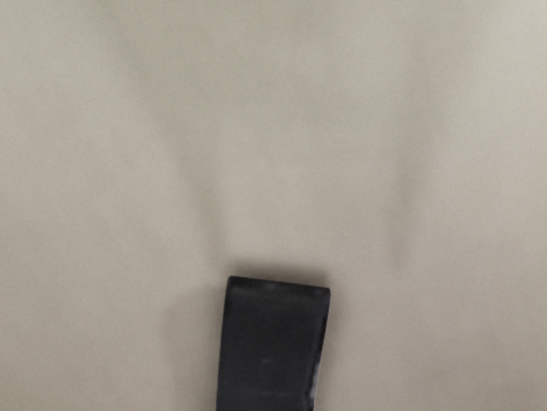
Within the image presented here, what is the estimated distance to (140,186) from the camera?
0.358 ft

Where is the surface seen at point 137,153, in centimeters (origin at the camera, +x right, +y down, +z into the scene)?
(-3.1, -1.1, 10.8)

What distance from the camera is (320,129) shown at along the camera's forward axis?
106 mm

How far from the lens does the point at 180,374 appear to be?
115mm

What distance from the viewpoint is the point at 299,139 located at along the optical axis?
106 mm

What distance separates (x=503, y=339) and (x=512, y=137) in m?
0.050

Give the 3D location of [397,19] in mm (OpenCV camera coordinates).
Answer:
(27, -39, 102)

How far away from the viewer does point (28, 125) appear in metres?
0.108

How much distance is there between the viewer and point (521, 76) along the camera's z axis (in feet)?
0.335

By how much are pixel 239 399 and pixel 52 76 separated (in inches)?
3.39

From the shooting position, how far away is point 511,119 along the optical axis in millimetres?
103

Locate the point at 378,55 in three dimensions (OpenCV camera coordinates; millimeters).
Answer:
(23, -32, 103)

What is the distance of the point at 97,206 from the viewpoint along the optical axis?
4.33 inches

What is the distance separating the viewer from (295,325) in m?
0.105
